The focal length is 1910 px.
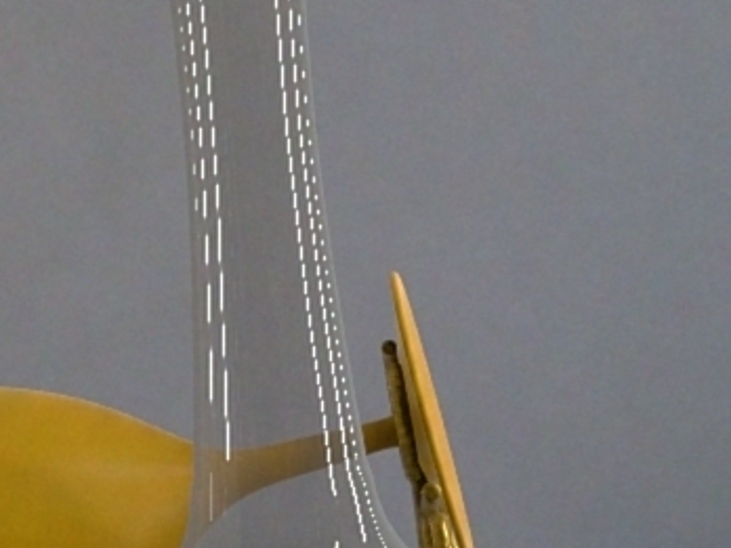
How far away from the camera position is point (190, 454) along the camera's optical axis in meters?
0.47

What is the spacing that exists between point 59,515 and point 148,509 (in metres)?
0.02

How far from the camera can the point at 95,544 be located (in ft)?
1.48

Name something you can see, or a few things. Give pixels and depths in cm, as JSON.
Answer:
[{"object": "gold wine glass rack", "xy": [437, 538], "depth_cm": 37.9}]

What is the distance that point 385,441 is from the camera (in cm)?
47.0

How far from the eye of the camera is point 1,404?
46.4 centimetres

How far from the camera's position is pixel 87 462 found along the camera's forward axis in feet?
1.49

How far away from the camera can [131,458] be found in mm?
460

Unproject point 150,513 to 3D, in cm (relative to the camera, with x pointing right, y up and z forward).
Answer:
(-5.1, -5.7, 45.8)

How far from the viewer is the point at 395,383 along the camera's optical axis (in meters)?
0.45

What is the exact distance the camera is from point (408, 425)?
1.472 ft

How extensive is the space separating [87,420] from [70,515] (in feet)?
0.09

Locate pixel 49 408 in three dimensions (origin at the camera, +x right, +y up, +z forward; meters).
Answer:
(-0.076, -0.032, 0.466)
